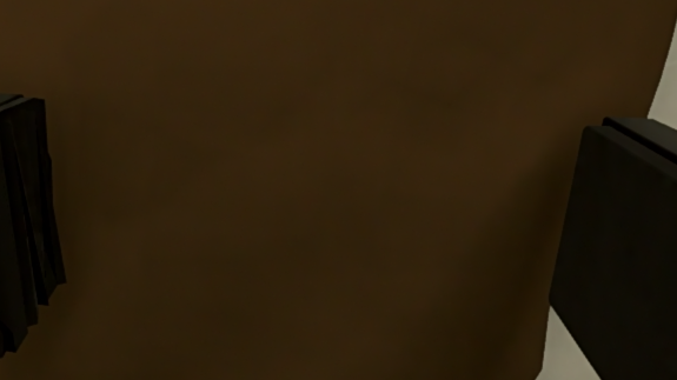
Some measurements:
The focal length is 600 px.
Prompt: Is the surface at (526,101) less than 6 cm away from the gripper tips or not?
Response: Yes

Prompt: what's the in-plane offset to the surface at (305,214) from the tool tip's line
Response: Left: 0.1 cm; down: 0.5 cm

